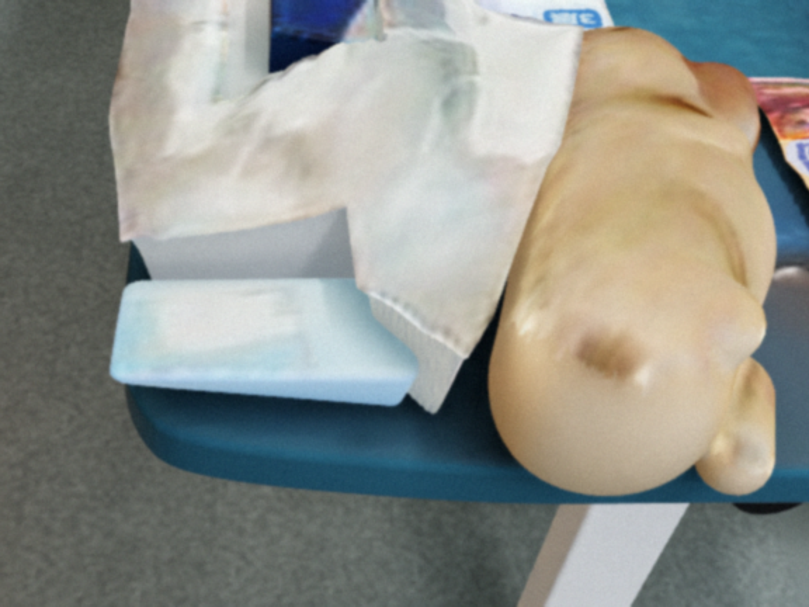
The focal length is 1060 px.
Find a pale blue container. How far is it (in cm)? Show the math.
Location: (306, 337)
Edge pixels: (116, 321), (405, 344)
Span in the image = sqrt((405 - 116)^2 + (344 - 321)^2) = 290 px
Actual span: about 10.4 cm
Depth = focal length * actual span / span in the image = 1060 * 10.4 / 290 = 38.0 cm
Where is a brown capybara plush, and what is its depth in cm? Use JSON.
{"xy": [666, 373], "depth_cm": 36.6}
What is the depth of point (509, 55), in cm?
47.7
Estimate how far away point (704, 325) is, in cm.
37.7
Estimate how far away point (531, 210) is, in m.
0.428
